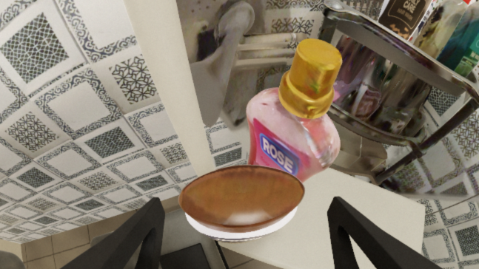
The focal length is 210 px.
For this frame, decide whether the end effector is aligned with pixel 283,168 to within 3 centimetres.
no
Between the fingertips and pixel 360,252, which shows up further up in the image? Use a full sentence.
The fingertips are further up in the image.
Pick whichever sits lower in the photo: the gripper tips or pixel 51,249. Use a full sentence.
Pixel 51,249 is lower in the photo.
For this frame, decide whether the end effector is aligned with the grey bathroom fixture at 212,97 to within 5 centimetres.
no
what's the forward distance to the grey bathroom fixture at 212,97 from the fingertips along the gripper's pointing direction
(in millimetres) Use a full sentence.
Ignoring sideways offset, the grey bathroom fixture at 212,97 is ahead of the fingertips along the gripper's axis by 331 millimetres.
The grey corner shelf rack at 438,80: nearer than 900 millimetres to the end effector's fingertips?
yes
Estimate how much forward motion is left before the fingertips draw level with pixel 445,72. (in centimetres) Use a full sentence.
Pixel 445,72 lies ahead of the gripper tips, along the gripper axis, by 16.4 centimetres.
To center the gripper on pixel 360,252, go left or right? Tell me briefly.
Relative to my fingers, pixel 360,252 is on my right.
